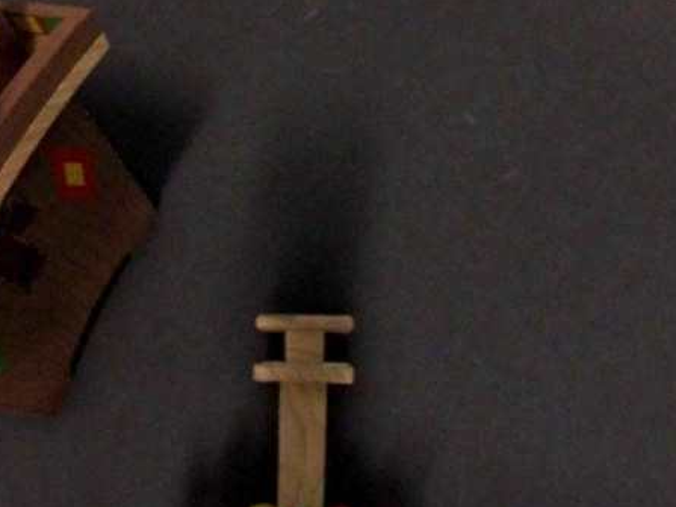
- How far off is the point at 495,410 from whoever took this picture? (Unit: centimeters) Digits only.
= 17
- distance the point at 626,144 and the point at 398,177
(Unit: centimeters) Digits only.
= 13
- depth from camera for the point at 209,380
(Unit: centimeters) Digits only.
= 17
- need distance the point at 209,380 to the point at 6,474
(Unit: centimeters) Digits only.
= 10
